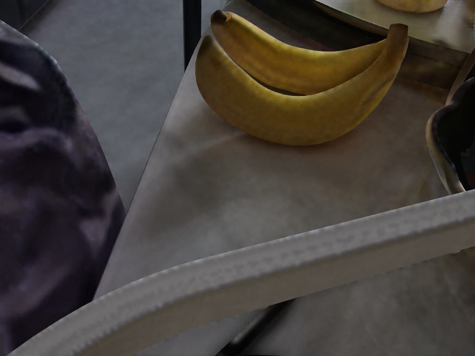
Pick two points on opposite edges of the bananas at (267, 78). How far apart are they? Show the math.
Real size ≈ 11.8 cm
Endpoints: (195, 73), (390, 87)
Apparent size = sqrt((390 - 195)^2 + (87 - 73)^2) = 196 px
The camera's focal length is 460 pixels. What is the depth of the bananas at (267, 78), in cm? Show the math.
Depth = focal length * real size / apparent size = 460 * 11.8 / 196 = 27.7 cm
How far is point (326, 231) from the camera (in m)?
0.153
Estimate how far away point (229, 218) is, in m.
0.268
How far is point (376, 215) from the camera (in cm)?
15.9
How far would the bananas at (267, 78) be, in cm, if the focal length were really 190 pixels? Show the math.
Depth = focal length * real size / apparent size = 190 * 11.8 / 196 = 11.4 cm
